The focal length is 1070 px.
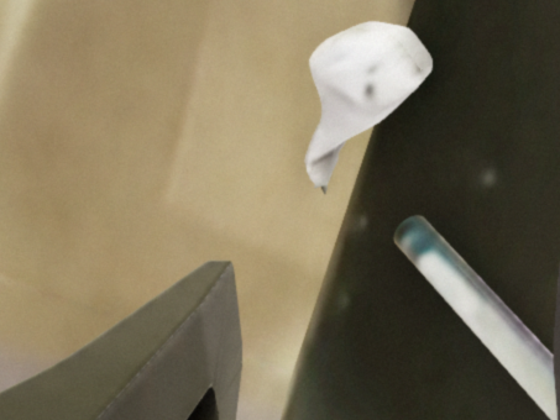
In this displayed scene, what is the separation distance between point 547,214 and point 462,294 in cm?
2.7

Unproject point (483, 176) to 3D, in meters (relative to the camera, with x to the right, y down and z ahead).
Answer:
(0.048, -0.008, 0.250)

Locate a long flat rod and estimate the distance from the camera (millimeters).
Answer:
(444, 271), 235 millimeters

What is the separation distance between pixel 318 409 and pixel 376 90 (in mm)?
77

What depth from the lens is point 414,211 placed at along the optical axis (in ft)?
0.853

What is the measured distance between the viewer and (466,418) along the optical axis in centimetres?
23.1

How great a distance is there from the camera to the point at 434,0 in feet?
0.919

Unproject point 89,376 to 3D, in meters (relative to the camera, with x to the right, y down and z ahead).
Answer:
(-0.014, 0.013, 0.086)

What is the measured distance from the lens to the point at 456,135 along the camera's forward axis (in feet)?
0.851

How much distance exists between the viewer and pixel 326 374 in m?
0.261

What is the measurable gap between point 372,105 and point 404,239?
3.5 cm

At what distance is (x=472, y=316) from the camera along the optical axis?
0.742ft

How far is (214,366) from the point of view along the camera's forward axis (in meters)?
0.111

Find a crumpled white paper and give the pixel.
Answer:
(364, 68)

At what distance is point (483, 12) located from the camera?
0.877ft
